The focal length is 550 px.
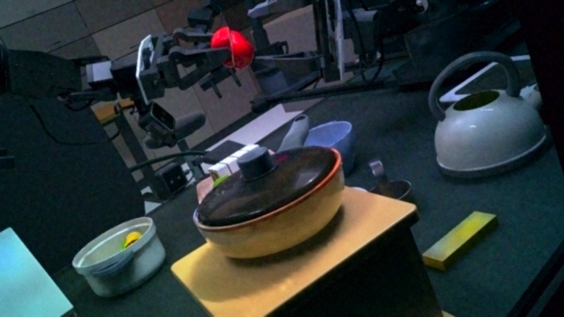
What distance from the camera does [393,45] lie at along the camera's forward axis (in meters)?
1.281

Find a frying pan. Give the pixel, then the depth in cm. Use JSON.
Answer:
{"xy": [319, 210], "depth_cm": 37.1}

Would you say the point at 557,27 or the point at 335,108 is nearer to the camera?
the point at 557,27

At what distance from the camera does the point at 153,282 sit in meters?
0.711

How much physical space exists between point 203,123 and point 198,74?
76.85 inches

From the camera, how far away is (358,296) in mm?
362

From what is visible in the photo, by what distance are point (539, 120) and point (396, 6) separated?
0.815 ft

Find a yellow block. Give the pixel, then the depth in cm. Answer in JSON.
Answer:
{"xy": [441, 255], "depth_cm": 48.2}

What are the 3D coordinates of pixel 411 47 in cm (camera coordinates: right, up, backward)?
(23.5, 20.2, -99.0)

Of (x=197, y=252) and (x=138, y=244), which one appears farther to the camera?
(x=138, y=244)

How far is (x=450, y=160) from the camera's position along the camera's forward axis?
0.619 m

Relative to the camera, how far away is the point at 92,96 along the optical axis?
74.8 centimetres

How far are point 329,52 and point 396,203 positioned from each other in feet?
1.330

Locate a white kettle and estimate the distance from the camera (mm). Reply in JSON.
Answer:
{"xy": [477, 151], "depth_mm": 591}

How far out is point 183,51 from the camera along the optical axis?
2.288 feet

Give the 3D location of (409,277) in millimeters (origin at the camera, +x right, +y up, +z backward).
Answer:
(89, -83, -380)

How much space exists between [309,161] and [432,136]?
42.4 cm

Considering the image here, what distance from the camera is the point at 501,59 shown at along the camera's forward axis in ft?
1.944

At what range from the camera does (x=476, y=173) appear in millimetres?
600

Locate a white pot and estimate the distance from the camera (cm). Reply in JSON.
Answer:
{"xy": [111, 279], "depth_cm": 70.0}

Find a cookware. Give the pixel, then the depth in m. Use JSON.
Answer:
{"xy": [271, 193], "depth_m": 0.370}
